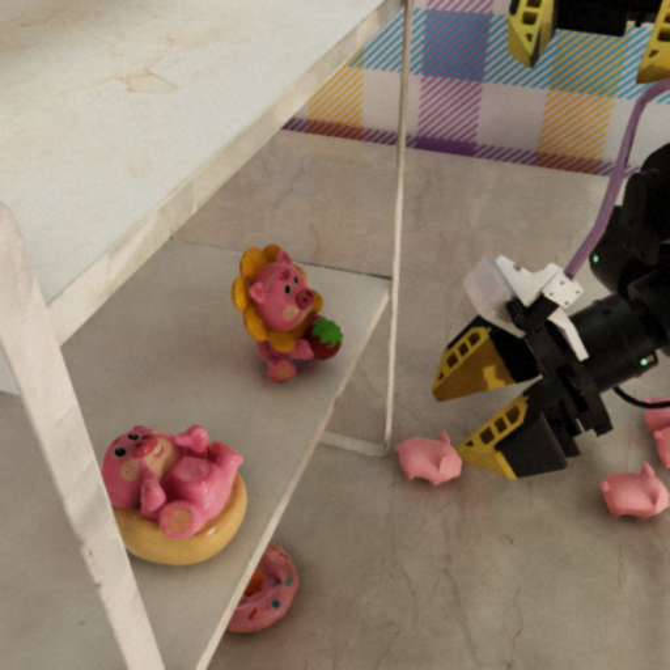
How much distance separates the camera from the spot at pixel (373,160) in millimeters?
approx. 955 millimeters

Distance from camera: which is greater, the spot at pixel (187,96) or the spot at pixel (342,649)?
the spot at pixel (342,649)

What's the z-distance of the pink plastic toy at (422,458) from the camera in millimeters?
approx. 514 millimeters

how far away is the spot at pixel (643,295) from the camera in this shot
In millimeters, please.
approx. 462 millimeters

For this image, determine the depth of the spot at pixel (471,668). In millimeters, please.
approx. 418 millimeters

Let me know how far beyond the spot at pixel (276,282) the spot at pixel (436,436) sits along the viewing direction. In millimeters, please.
approx. 211 millimeters

